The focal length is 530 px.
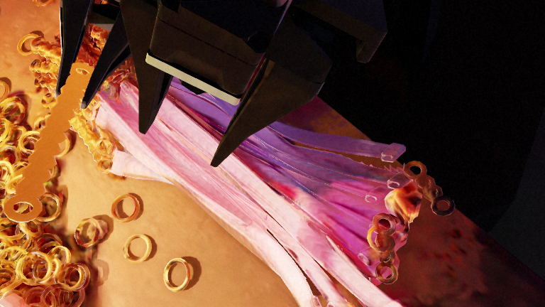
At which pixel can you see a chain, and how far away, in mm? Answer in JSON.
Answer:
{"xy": [44, 159], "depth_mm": 287}

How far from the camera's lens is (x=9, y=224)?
0.523m

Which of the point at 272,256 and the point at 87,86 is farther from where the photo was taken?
the point at 272,256

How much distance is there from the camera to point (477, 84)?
98.6 centimetres

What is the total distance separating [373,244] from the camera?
0.397 metres

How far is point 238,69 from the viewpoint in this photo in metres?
0.120

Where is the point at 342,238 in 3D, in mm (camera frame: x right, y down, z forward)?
(55, 66, 411)

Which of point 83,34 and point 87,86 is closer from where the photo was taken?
point 87,86

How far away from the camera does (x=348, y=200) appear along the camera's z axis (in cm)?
44.1

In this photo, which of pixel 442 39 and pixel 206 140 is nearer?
pixel 206 140

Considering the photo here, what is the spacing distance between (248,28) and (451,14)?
103.9 cm

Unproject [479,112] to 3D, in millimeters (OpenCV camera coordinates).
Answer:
(380, -75, 964)

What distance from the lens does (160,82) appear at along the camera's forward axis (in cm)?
22.2

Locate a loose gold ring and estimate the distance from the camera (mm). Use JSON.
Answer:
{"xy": [177, 259], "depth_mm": 480}

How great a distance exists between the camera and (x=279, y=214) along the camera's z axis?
1.413 ft

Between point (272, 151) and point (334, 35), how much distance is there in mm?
671

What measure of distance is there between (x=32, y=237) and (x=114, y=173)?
10.3 centimetres

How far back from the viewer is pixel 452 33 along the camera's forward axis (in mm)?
1037

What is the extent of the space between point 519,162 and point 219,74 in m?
0.907
